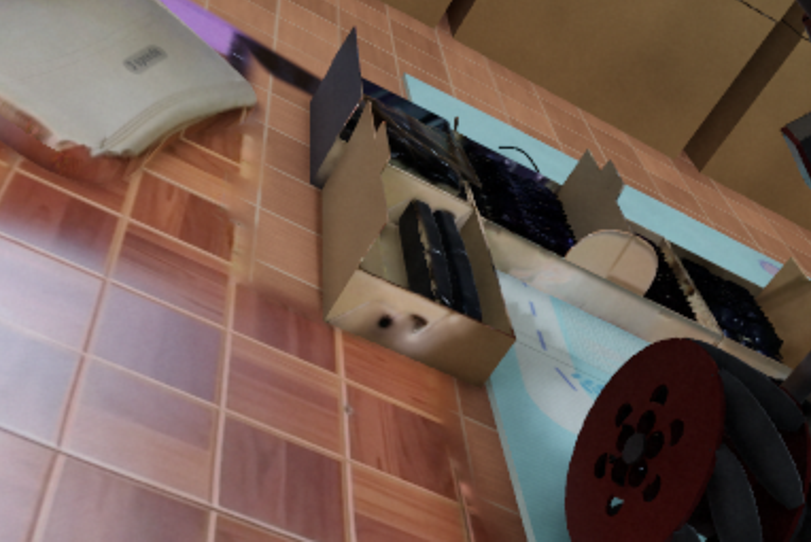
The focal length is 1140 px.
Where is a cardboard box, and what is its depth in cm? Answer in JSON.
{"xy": [383, 294], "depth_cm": 95.6}
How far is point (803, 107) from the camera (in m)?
2.081
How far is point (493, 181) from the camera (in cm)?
132.5
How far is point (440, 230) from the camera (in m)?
1.160
